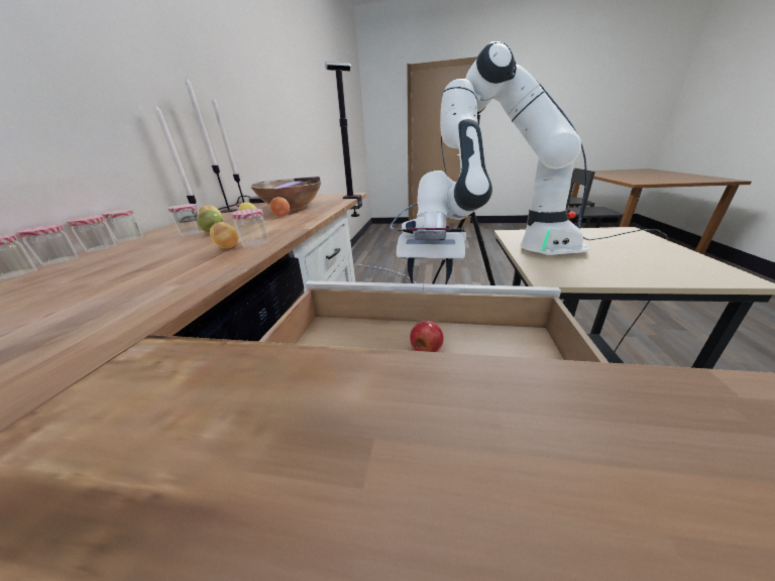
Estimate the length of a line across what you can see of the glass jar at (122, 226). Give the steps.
Physical size: about 10.2 cm
Opposite edges: (116, 211), (128, 241)
Apparent size = sqrt((128 - 116)^2 + (241 - 211)^2) = 32 px
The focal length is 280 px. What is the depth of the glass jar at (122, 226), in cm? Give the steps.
Depth = focal length * physical size / apparent size = 280 * 10.2 / 32 = 89.2 cm
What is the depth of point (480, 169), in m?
0.73
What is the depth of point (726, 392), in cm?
28.3
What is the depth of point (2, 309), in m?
0.54
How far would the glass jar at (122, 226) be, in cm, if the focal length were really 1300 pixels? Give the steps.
Depth = focal length * physical size / apparent size = 1300 * 10.2 / 32 = 414.4 cm
